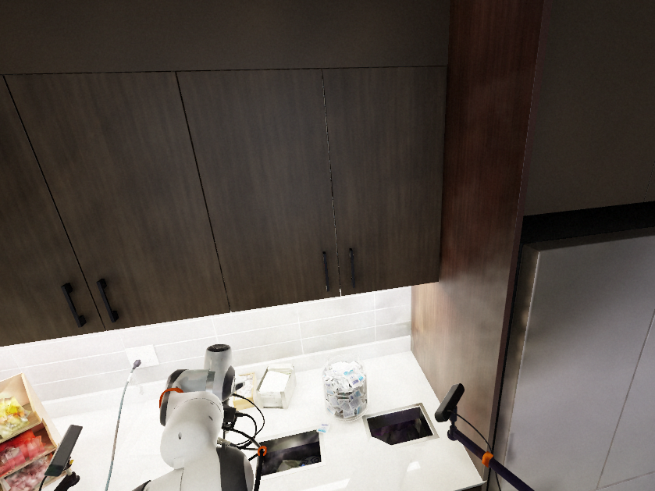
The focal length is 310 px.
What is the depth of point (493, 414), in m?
1.01
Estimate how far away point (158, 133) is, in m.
0.92
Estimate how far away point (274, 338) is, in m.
1.61
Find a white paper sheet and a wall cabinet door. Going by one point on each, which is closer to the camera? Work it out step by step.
White paper sheet: pixel (382, 462), depth ~ 121.0 cm
Wall cabinet door: pixel (158, 267), depth ~ 105.2 cm
Comparison: 105.2 < 121.0
Closer to the camera: wall cabinet door
